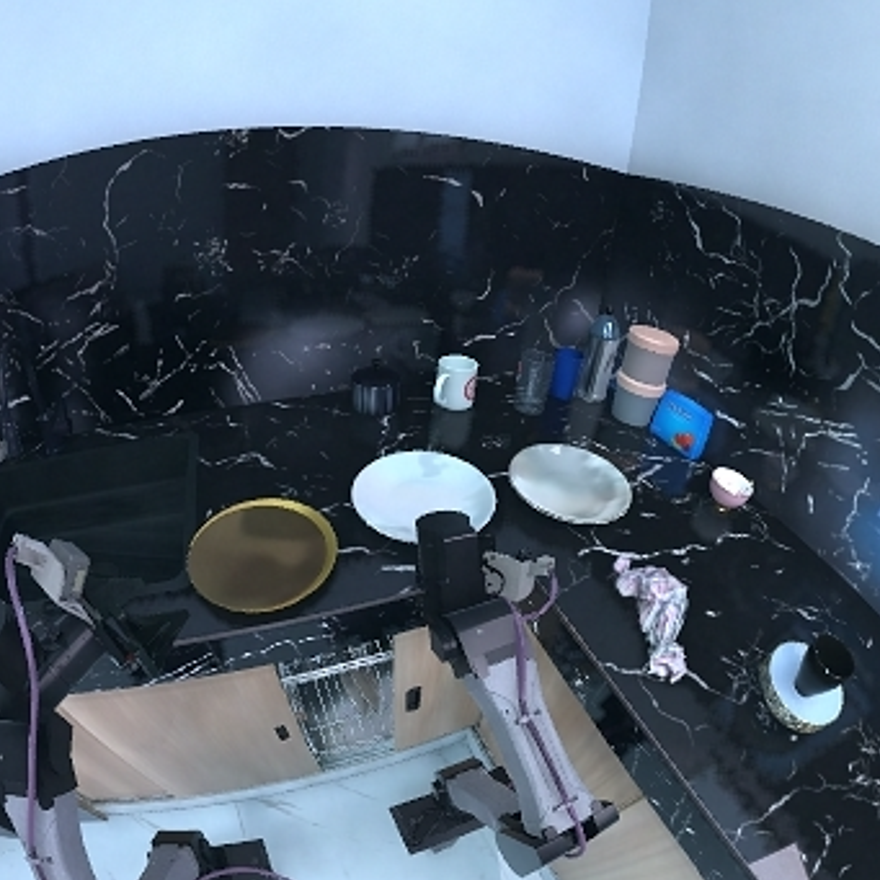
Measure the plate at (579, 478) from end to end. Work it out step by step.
Actual size ≈ 23.1 cm
Opposite edges: (508, 468), (631, 499)
Apparent size = √((631 - 508)² + (499 - 468)²) = 127 px
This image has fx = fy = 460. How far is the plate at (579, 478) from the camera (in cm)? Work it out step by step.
Distance from the camera = focal length × actual size / apparent size = 460 × 23.1 / 127 = 83.7 cm
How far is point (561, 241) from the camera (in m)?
1.072
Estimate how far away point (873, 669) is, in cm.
49.6
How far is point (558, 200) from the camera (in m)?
1.001
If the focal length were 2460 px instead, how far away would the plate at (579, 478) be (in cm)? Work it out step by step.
Distance from the camera = focal length × actual size / apparent size = 2460 × 23.1 / 127 = 447.4 cm
